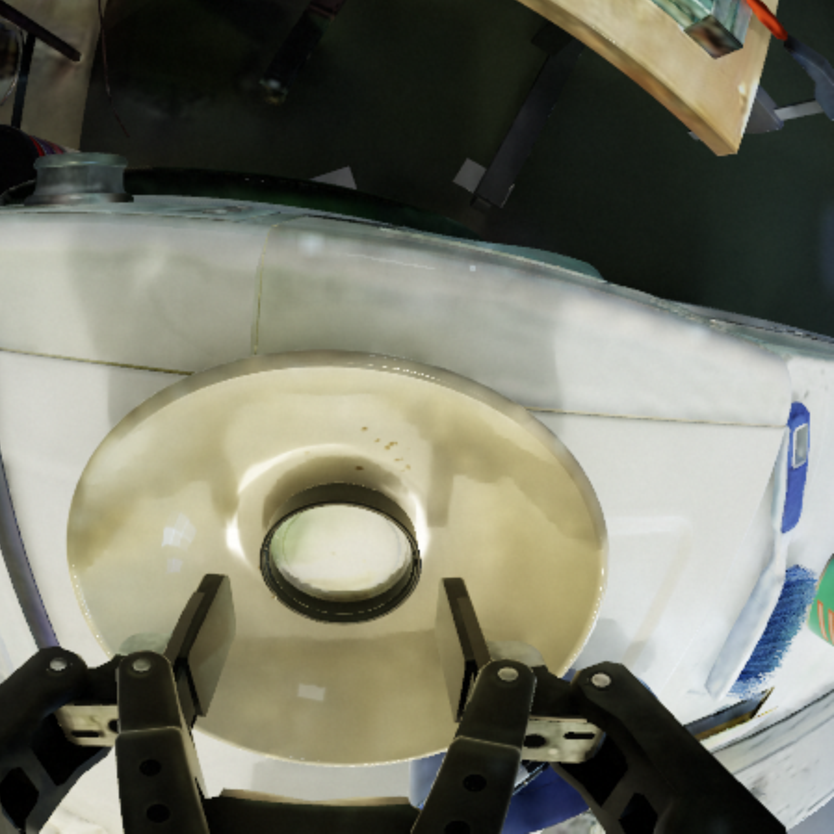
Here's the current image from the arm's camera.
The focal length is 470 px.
What left/right and up/down correction puts the short grey cylinder @ (52, 175) dead ahead of the jaws? 5.4 in to the left, then 5.8 in up
the 3d offset from hand to pixel (331, 612) in hand frame 0.1 in to the left, then 0.8 in down, then 0.7 in forward
How far are you from the black-rimmed lid @ (324, 576)? Measure from the fingertips. Approx. 0.9 in
Lateral shift needed to align the end effector with pixel (751, 543)? 12.1 in to the right
Find the gripper-frame vertical offset from the pointing axis to pixel (751, 543). 3.5 in down
how far do I still have to push forward to be even with the short grey cylinder @ (52, 175) Approx. 2.8 in
If the gripper moves 2 in in the direction it points, is it still short of pixel (751, 543), or not? Yes
